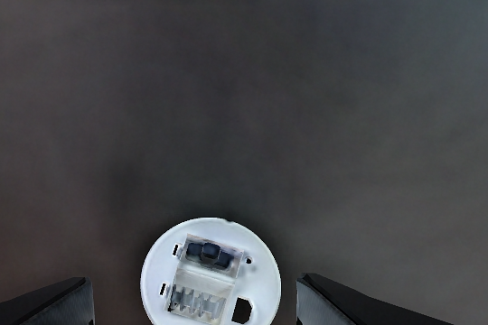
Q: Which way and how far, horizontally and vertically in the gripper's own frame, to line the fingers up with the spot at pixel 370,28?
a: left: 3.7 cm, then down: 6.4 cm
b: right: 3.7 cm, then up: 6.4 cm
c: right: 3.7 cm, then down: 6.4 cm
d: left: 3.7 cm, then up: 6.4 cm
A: b
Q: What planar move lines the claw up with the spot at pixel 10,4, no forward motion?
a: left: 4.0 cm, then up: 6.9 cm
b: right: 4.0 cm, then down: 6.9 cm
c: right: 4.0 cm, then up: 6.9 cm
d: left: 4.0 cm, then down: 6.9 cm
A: a
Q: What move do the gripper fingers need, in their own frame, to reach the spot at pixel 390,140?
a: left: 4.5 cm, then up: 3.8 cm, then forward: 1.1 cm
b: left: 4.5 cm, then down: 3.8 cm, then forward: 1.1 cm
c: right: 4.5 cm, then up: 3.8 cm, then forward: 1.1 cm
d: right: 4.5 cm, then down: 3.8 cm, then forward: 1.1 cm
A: c
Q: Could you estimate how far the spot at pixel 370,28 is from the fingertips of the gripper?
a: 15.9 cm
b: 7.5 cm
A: b
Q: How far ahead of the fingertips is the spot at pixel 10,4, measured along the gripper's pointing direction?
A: 0.7 cm
